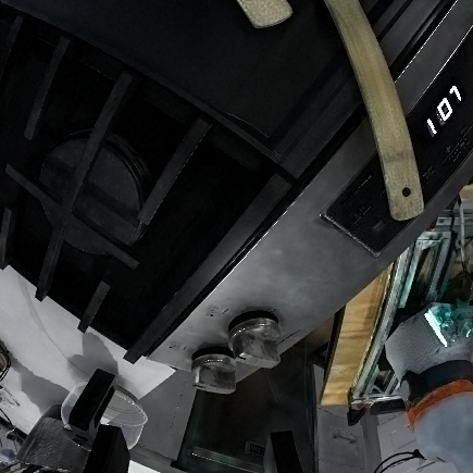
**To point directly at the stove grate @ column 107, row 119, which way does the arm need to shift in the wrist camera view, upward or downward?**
up

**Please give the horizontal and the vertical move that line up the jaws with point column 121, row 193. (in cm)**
left 7.1 cm, then up 6.1 cm

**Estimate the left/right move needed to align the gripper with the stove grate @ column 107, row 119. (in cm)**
left 6.5 cm

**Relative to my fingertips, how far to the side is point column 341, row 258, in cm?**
right 11.9 cm

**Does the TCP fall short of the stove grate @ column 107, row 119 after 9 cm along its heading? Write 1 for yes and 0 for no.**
1

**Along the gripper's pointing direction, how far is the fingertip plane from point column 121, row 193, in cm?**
roughly 17.6 cm

